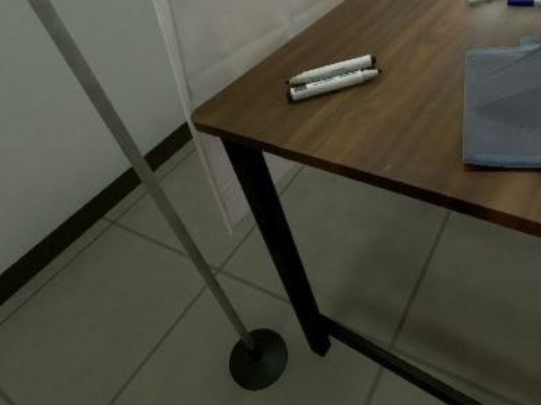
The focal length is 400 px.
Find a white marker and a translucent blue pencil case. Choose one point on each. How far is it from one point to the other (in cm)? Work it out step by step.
White marker: at (345, 64), depth ~ 58.3 cm
Translucent blue pencil case: at (524, 131), depth ~ 39.7 cm
Offset in the image plane ~ 19.2 cm
Depth offset = 58.3 - 39.7 = 18.6 cm
Straight-line distance = sqrt(offset in the image plane**2 + depth offset**2) = sqrt(19.2**2 + 18.6**2) = 26.7 cm
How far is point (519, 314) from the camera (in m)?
1.004
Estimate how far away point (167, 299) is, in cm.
128.7
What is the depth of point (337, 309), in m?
1.127
